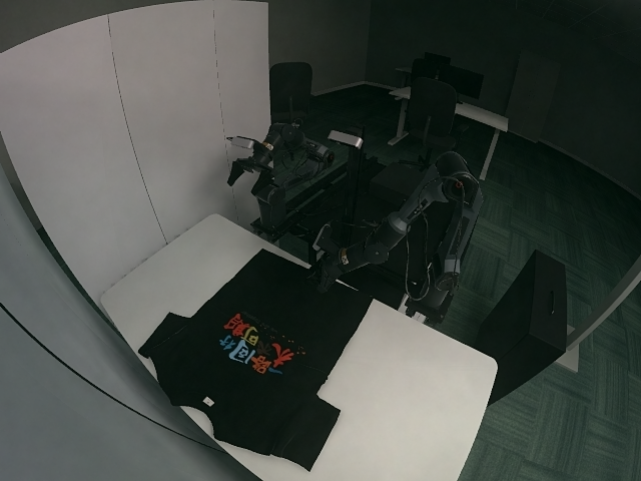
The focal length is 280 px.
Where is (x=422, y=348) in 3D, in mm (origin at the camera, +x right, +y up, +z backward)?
(287, -304, -727)

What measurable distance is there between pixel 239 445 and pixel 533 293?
1172 millimetres

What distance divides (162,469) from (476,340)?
5.694 ft

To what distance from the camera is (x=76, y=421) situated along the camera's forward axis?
177 mm

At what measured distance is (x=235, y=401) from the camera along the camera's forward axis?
59.8 centimetres

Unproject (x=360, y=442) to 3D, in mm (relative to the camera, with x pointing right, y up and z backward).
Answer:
(92, -468, -539)

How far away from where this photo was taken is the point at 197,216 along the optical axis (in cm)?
115.9

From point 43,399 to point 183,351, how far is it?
57.4 centimetres

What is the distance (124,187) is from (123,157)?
0.11 meters

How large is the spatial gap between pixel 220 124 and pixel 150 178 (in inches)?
14.45

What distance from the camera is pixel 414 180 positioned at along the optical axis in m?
1.24

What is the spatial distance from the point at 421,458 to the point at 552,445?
4.465 ft

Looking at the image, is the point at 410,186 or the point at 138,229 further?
the point at 410,186

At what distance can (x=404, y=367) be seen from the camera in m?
0.69

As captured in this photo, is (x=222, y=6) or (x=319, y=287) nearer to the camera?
(x=319, y=287)

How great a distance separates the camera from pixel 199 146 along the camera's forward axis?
1013mm

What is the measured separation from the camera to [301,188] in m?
2.68

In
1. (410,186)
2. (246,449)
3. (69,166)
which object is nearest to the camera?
(246,449)

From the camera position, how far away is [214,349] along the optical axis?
0.70 metres

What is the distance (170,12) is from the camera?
620 mm

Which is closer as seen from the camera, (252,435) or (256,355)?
(252,435)

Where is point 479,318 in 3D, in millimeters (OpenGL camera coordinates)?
(1059, -518, -1643)

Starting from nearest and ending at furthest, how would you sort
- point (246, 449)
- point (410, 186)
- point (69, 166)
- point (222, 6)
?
point (246, 449) → point (69, 166) → point (222, 6) → point (410, 186)
